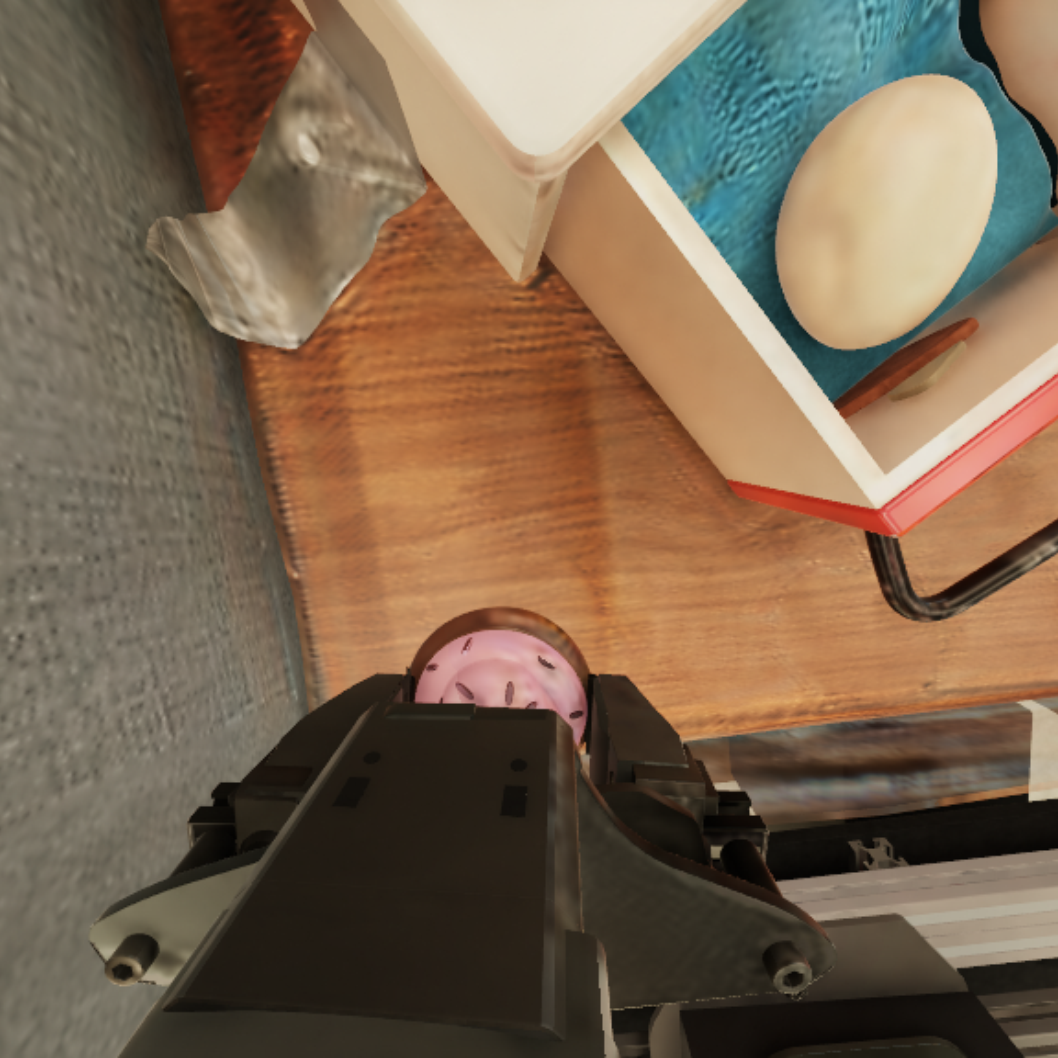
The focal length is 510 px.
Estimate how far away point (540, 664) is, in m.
0.123
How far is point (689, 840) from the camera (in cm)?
7.7
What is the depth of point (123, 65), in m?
0.171
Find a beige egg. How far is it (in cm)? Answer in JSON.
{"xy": [886, 179], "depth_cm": 10.7}
